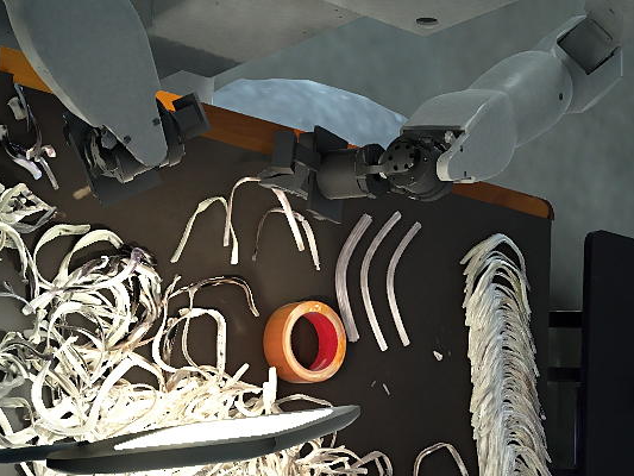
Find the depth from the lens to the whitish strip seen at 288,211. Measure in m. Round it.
1.5 meters
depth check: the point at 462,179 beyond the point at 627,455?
No
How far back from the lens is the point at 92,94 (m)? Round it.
1.0 meters
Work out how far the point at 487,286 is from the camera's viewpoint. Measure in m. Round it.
1.8 meters
